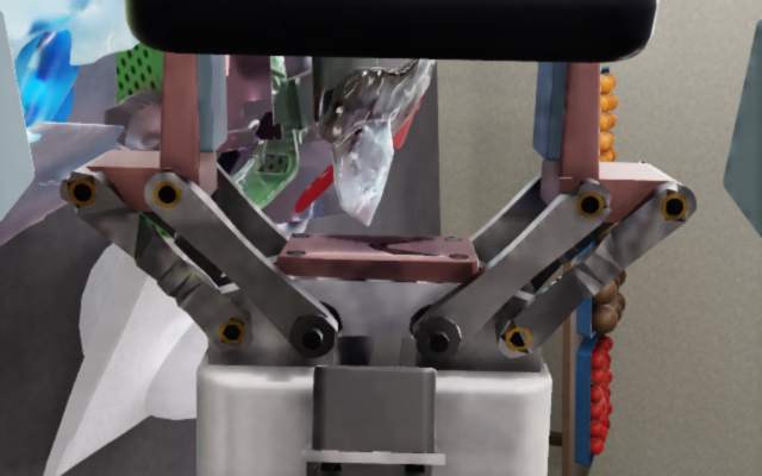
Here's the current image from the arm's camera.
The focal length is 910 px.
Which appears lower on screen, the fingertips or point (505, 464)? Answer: In the 2D image, point (505, 464) appears lower than the fingertips.
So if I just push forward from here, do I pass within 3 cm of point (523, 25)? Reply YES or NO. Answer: YES.
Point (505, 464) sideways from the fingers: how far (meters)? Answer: Roughly 0.029 m right for point (505, 464).
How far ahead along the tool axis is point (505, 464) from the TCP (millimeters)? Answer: About 51 mm.
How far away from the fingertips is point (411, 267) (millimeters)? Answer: Close to 102 mm.
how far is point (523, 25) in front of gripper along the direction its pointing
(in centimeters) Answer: About 1.3 cm along the axis.
